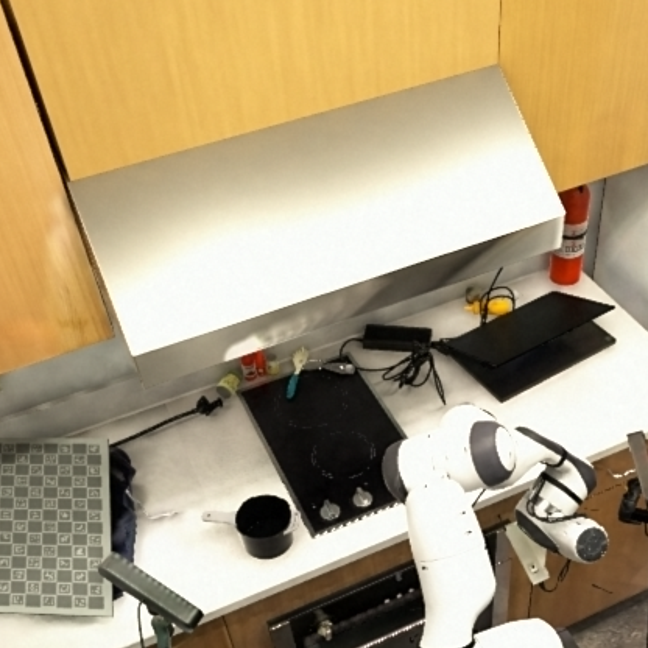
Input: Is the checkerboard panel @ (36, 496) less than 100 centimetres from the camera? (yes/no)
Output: no
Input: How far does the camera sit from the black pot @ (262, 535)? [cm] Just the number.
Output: 190
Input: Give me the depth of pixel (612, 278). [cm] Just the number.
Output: 246
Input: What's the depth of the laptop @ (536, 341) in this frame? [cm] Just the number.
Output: 213
